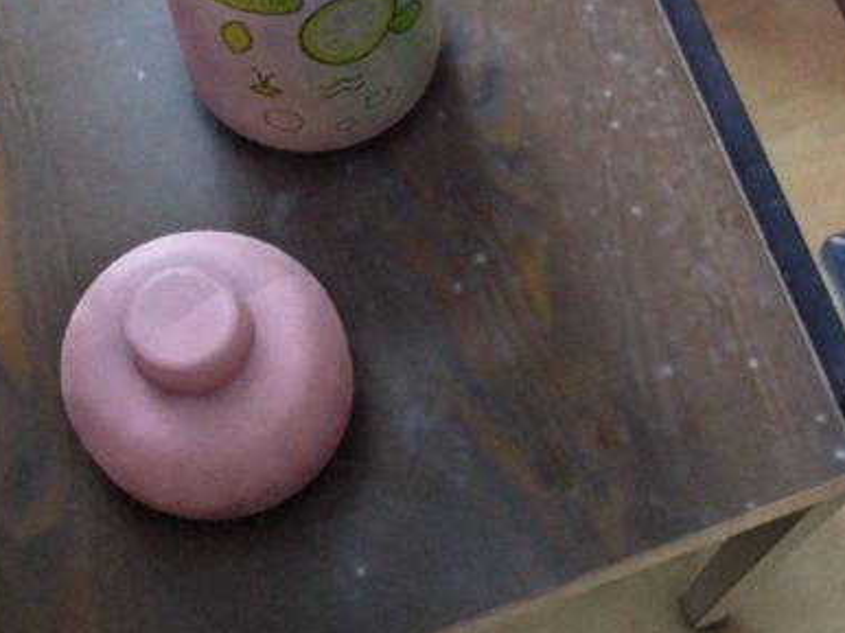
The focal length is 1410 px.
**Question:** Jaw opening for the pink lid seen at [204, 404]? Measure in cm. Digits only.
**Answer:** 10.7

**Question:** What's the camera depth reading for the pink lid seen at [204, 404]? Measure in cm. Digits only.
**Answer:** 49.9

